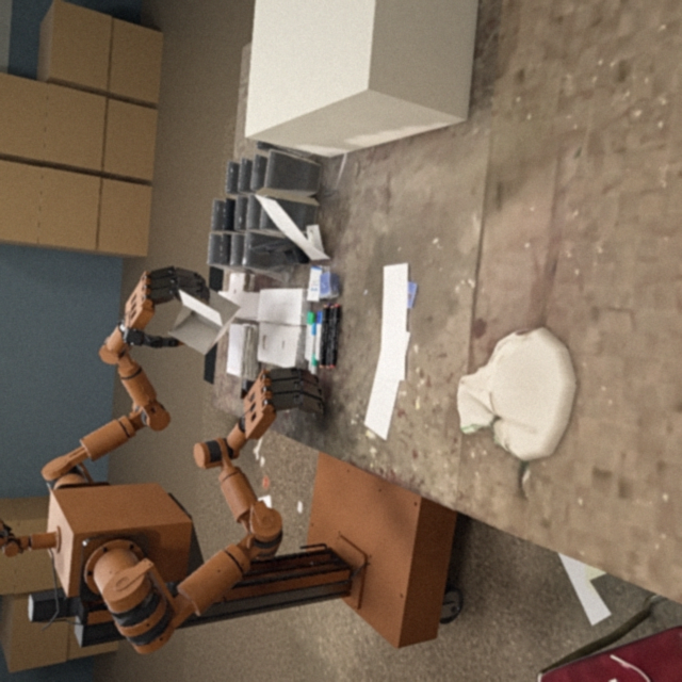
Question: What distance separates the long white strip at (293, 230) from the camera? Use a full sentence.
Answer: From where the picture was taken, the long white strip at (293, 230) is about 1.68 m away.

Question: What's the distance between the long white strip at (293, 230) and pixel (81, 563)? Use a full sentence.
Answer: The 3D distance between the long white strip at (293, 230) and pixel (81, 563) comes to 0.94 m.

Question: At what distance from the camera does pixel (377, 492) appear? Use a full sentence.
Answer: From where the picture was taken, pixel (377, 492) is about 2.15 m away.

